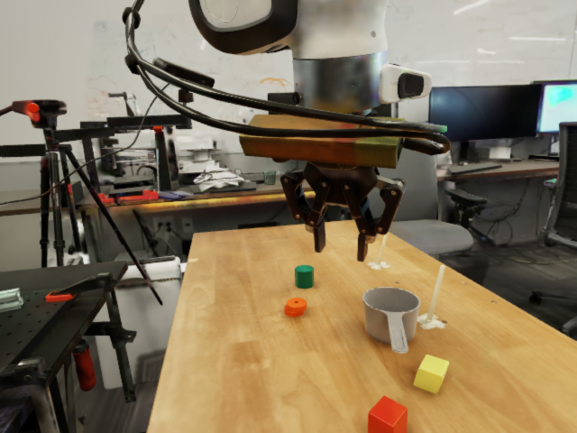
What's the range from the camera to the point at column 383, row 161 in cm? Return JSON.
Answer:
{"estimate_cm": 26.1}
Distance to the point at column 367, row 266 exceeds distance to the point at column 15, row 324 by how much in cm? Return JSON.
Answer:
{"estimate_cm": 33.4}
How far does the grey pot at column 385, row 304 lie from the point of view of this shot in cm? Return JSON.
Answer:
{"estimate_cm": 58.7}
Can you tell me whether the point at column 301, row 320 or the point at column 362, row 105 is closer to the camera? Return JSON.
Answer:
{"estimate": "point at column 362, row 105"}
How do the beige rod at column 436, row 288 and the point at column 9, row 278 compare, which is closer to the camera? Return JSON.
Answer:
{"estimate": "beige rod at column 436, row 288"}
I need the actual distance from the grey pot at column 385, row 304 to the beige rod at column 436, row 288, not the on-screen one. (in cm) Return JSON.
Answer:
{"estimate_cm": 8.6}
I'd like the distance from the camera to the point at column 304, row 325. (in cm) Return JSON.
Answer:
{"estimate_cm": 58.9}
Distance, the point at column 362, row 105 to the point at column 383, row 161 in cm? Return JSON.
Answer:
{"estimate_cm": 7.9}
